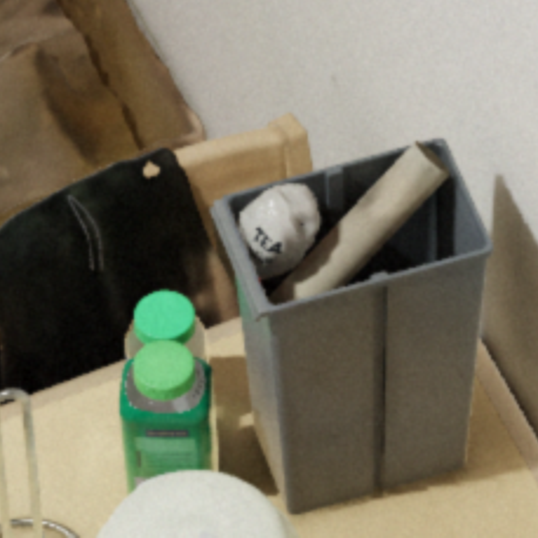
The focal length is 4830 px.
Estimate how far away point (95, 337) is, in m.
4.847
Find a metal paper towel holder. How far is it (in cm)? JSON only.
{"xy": [5, 525], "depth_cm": 454.1}
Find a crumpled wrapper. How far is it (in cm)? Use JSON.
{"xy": [287, 233], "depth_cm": 442.5}
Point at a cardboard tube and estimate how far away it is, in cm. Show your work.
Position in the image: (341, 266)
Edge pixels: (341, 218), (376, 251)
Size in pixels = √((376 − 341)² + (251 − 218)²) = 48 px
True size ≈ 4.4 cm
Distance from the camera = focal length × true size ÷ size in pixels = 4830 × 4.4 ÷ 48 = 442.8 cm
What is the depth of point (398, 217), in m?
4.468
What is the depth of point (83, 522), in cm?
466.9
